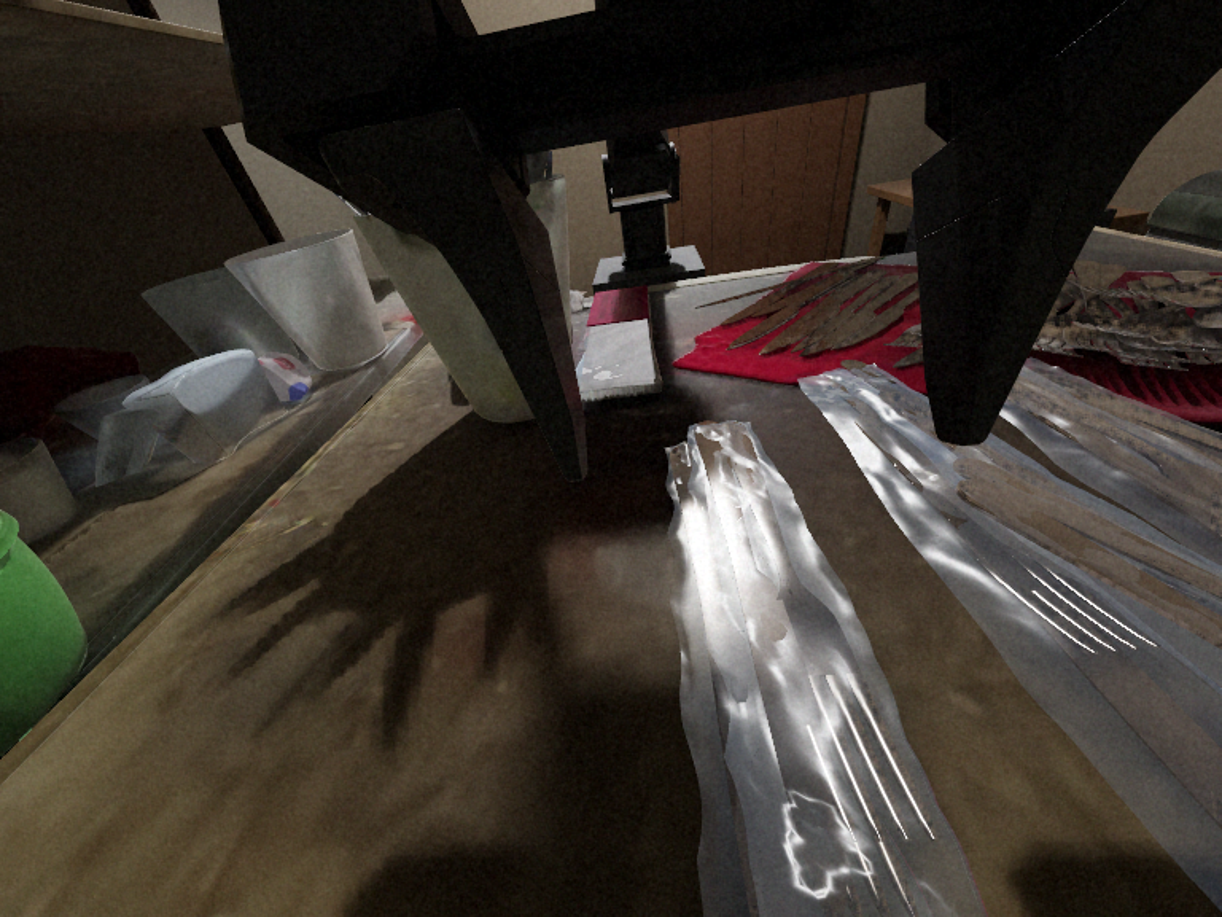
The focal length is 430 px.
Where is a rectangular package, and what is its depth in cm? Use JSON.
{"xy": [616, 346], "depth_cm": 32.7}
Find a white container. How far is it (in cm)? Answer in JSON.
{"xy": [214, 403], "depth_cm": 58.5}
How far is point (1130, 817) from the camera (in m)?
0.097
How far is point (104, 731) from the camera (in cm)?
15.2
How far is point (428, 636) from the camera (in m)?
0.163
